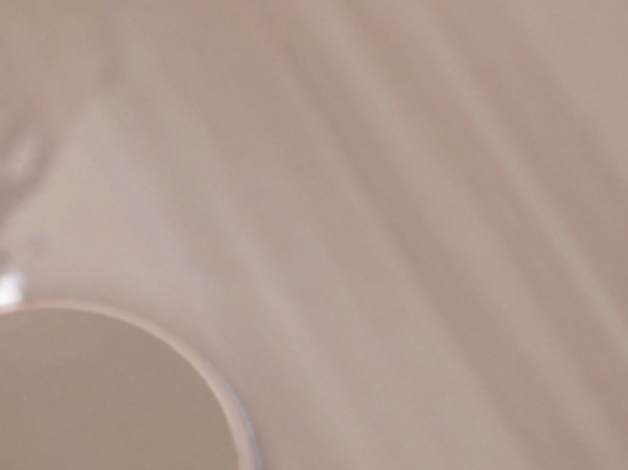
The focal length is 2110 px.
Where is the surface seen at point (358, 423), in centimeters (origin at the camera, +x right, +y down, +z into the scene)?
(0.5, 2.3, 25.4)

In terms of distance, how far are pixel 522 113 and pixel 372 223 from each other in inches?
1.14

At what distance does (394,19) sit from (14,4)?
2.05 inches

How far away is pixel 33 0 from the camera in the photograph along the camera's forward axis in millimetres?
284

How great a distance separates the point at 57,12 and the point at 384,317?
0.205 ft

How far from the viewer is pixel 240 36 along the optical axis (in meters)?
0.285

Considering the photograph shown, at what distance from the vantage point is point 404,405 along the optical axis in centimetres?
25.6

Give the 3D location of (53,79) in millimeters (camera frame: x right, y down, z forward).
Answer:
(-34, -20, 277)

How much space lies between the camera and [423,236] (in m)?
0.271

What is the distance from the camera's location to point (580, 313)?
0.877 ft

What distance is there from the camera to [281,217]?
0.269 m

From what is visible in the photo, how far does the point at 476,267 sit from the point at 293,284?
24mm

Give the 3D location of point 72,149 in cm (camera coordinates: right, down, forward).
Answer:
(-3.1, -1.1, 27.1)

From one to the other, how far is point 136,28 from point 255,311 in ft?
0.154

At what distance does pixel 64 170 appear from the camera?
0.269 m

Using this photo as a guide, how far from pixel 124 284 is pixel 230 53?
4.0cm

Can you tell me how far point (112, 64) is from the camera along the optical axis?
28.0 centimetres

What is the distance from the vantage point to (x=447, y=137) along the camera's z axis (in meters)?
0.280
